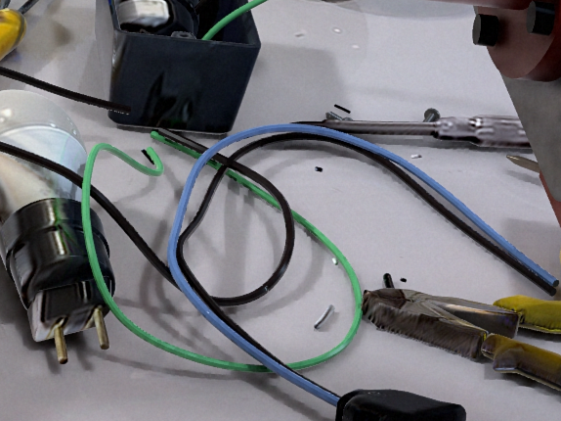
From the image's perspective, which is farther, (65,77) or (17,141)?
(65,77)

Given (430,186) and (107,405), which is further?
(430,186)

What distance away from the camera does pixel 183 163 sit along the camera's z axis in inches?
52.07

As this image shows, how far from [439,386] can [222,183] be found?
0.17m

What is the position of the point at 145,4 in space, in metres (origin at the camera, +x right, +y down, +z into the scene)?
(-0.062, -0.094, 1.368)

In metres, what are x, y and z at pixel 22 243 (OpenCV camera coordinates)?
(-0.101, 0.013, 1.177)

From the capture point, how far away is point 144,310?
3.961 ft

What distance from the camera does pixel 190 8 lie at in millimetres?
1381

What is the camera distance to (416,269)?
1277mm

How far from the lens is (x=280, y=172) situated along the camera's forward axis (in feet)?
4.37

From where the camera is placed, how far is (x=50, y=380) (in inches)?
45.27

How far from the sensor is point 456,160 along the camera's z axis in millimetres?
1373

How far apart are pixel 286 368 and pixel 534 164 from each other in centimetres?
24.0

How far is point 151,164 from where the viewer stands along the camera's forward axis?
1.32 m

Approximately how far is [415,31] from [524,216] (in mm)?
182

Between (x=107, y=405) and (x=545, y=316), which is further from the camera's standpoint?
(x=545, y=316)

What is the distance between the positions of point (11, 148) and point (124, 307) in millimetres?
79
